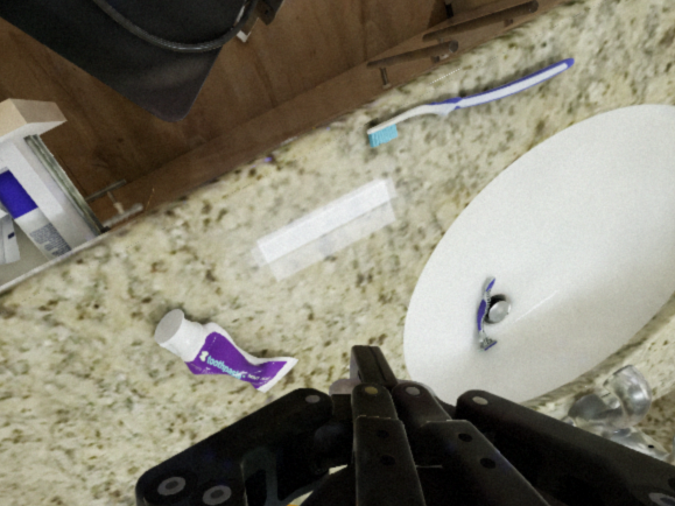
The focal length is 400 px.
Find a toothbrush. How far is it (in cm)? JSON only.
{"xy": [377, 136], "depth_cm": 30.7}
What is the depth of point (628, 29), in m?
0.332
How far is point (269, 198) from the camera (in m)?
0.319
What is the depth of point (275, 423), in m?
0.102
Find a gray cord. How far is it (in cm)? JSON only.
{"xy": [134, 28], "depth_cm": 31.9}
